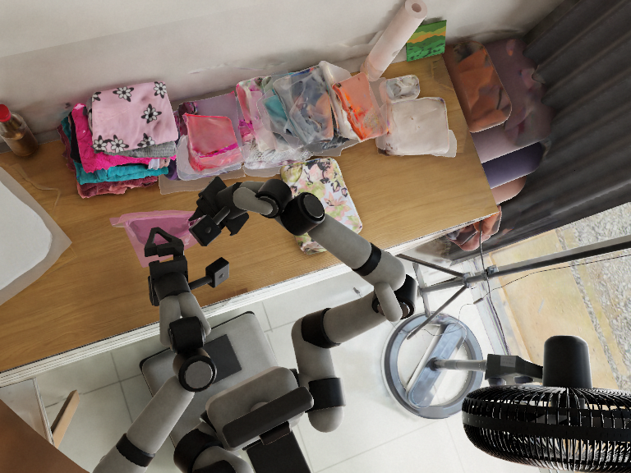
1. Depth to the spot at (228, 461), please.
1.23 meters.
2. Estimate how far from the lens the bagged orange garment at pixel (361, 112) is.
1.57 meters.
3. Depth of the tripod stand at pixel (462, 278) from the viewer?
2.37 meters.
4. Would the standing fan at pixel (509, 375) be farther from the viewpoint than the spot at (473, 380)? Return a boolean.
False
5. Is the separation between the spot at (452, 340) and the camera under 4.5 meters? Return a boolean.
True
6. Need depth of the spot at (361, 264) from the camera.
1.17 meters.
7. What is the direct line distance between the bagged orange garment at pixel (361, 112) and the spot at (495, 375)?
1.13 meters.
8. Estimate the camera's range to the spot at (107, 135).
1.33 meters.
